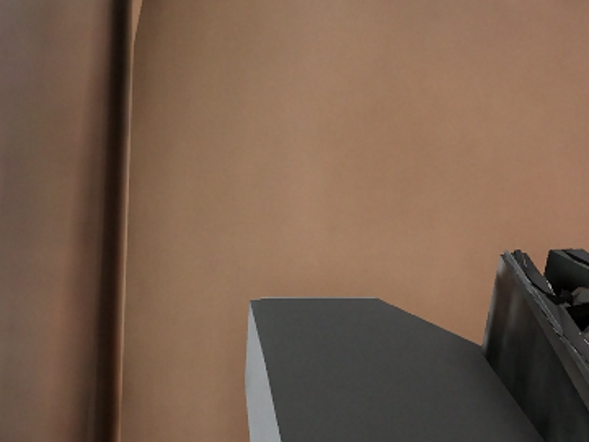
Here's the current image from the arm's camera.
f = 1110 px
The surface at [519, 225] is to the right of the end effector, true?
Yes
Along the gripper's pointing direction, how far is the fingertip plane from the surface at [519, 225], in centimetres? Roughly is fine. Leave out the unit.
4
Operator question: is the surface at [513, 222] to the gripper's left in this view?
No
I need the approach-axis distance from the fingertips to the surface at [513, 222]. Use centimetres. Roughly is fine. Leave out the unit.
4
